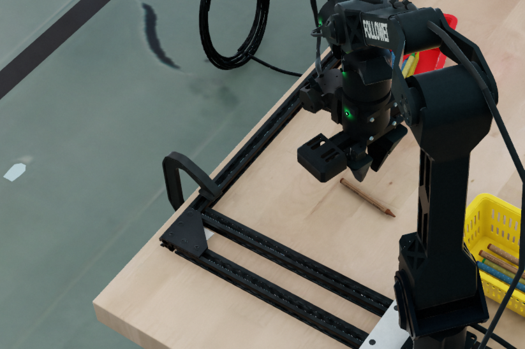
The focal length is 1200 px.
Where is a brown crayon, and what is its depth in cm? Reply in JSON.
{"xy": [358, 192], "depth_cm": 154.9}
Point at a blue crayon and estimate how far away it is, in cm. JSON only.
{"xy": [502, 278], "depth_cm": 143.6}
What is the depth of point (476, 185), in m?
1.547
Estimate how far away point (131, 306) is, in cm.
147.2
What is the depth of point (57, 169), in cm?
277.9
